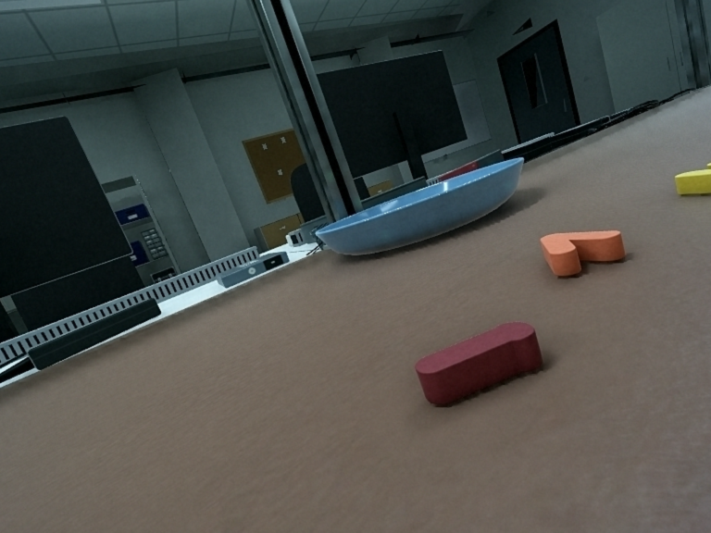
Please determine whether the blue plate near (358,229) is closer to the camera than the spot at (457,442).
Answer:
no
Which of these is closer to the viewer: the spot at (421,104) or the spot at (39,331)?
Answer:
Should be the spot at (39,331).
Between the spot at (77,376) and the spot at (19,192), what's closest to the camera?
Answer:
The spot at (77,376), by the look of it.
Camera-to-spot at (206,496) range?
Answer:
Depth: 0.071 m.
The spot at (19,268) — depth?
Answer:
It's about 0.709 m away.
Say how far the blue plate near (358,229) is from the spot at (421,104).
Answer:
That's roughly 1.176 m.
